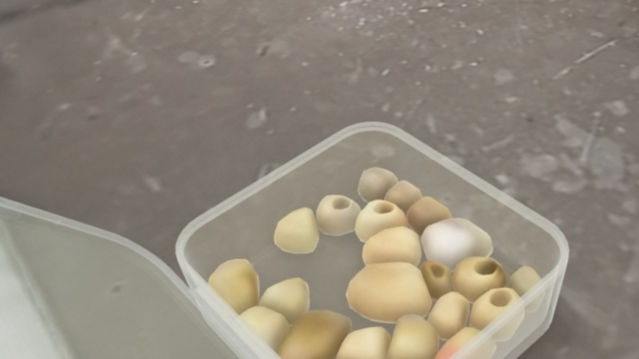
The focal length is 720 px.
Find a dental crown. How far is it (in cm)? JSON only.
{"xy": [396, 292], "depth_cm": 13.4}
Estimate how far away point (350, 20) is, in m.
0.225
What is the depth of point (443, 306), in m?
0.133
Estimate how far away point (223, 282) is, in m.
0.139
